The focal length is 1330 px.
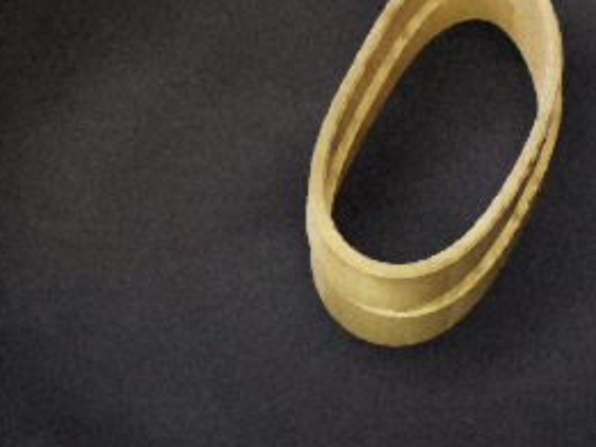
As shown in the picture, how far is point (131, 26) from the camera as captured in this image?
17.4 centimetres

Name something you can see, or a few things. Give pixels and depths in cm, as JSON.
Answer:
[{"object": "rubber band", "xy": [450, 274], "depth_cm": 13.0}]

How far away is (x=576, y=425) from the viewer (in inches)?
4.91

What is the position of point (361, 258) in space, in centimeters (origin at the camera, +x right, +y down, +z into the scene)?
(0.6, 0.3, 13.0)

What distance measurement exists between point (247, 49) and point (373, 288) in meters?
0.053

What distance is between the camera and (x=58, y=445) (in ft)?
0.415

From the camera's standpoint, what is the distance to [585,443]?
0.123 metres

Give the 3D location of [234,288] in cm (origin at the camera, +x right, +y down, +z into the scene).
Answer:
(-0.7, 0.7, 14.5)

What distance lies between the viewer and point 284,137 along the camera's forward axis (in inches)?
6.40

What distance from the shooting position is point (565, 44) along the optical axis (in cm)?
16.7

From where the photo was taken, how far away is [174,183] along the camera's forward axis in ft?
0.518

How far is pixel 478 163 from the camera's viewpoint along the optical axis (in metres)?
0.156
